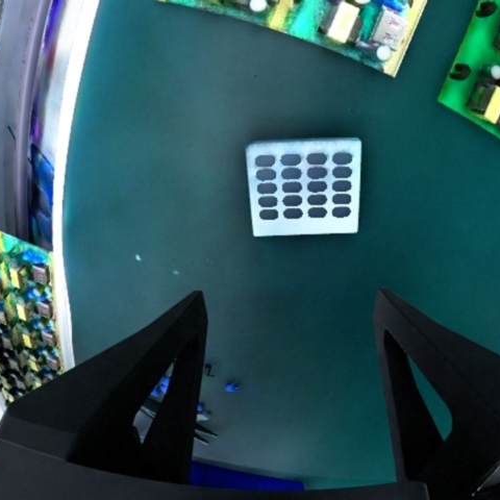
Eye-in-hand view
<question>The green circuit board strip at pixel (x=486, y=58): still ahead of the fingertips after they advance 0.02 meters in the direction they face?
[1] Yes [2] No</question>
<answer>1</answer>
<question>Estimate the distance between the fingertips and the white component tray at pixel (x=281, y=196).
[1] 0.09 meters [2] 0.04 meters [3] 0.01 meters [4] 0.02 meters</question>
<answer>2</answer>
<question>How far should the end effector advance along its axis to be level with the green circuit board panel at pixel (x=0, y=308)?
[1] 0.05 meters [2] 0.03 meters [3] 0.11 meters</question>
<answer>1</answer>
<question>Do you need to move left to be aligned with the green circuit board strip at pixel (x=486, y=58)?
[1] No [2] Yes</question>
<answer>1</answer>
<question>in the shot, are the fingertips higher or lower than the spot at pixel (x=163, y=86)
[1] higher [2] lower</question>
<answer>2</answer>
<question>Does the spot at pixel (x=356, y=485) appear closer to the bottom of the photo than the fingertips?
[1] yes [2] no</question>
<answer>1</answer>
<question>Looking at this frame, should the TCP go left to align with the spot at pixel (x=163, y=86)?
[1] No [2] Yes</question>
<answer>2</answer>
